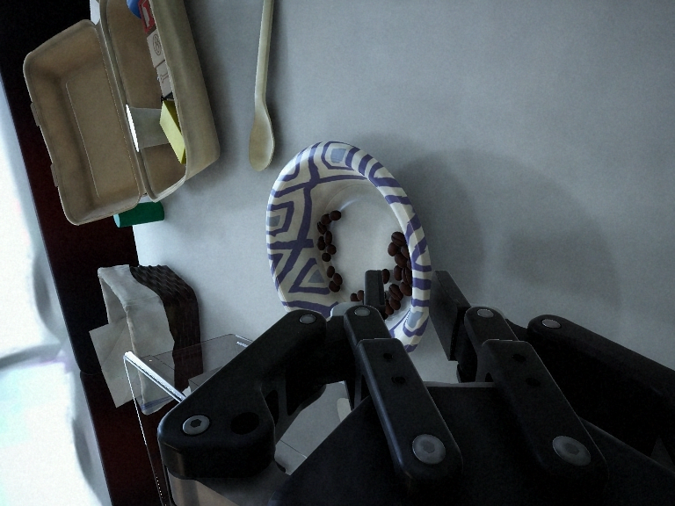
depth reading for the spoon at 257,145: 13.1 inches
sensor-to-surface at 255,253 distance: 15.2 inches
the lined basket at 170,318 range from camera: 20.0 inches
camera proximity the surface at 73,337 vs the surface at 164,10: The surface at 164,10
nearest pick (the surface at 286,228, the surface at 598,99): The surface at 598,99
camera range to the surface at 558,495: 2.5 inches
